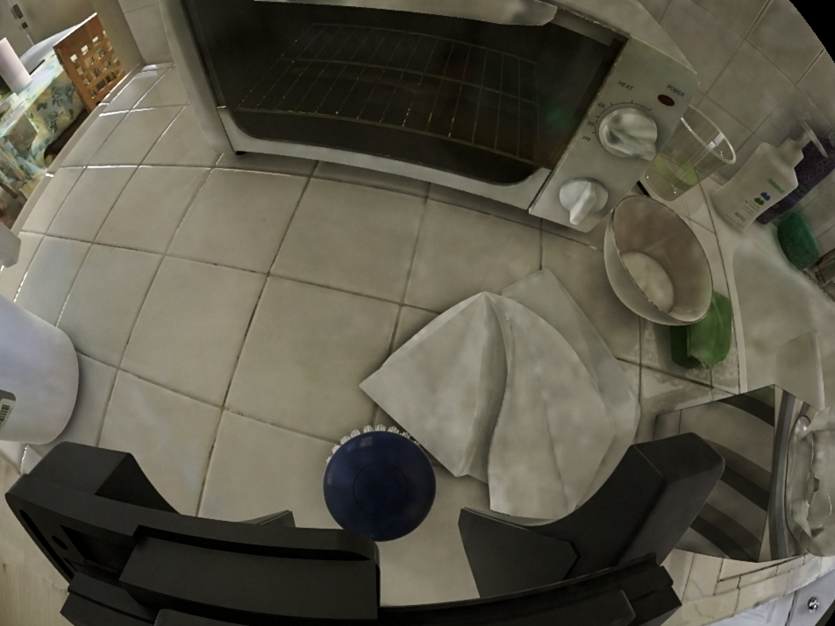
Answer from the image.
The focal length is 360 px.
Operator: does the gripper need to shift left to line up with the beige bowl at (636, 266)
Answer yes or no.
Robot: no
Operator: Which is closer to your fingertips, point (353, 190) or the white cloth at (540, 418)?
Robot: the white cloth at (540, 418)
Operator: My fingers vs the dish brush at (401, 492): how far apart, left to right?
Robot: 0.012 metres right
Operator: What left-right and up-down translation of the end effector aligns it with point (330, 360), leaving depth alone?
Robot: 0.031 metres left, then 0.015 metres up
Operator: To get my fingers lined up with point (346, 508), which way and how far do I move sideways?
Robot: 0.014 metres left
